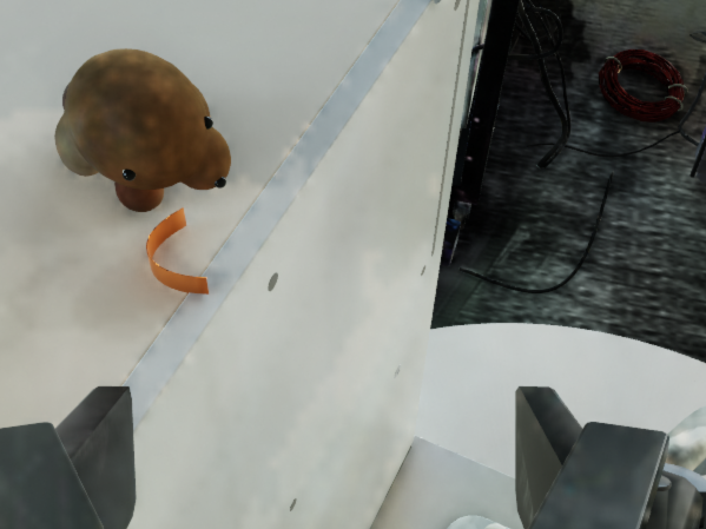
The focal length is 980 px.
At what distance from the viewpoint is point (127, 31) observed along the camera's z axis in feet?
0.951

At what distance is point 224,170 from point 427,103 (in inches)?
5.25

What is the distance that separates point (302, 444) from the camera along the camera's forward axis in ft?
1.160

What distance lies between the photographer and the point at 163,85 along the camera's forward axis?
21.3cm

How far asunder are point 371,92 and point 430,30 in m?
0.046

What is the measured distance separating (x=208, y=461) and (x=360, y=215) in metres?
0.096

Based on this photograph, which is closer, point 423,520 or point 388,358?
point 388,358

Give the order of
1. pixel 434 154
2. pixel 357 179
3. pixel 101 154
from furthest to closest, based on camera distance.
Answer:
1. pixel 434 154
2. pixel 357 179
3. pixel 101 154

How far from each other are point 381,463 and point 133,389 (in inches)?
13.46

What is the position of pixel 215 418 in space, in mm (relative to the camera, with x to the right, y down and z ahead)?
(-36, 40, 254)

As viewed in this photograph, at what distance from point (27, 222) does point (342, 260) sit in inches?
4.13

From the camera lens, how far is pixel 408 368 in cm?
50.7

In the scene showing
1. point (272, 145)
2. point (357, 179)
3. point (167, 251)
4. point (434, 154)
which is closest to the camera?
point (167, 251)

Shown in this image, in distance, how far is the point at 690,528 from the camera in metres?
0.106

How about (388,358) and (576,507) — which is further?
(388,358)

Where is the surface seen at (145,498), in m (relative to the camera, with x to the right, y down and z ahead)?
(-0.049, 0.055, 0.229)

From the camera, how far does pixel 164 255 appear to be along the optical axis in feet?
0.783

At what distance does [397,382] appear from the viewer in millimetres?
493

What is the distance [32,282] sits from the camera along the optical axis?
9.16 inches

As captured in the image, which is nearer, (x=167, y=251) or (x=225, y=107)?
(x=167, y=251)

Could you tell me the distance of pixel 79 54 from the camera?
28.3cm

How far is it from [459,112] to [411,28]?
10.5 centimetres

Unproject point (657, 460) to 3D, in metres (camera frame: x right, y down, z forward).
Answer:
(0.032, 0.021, 0.104)
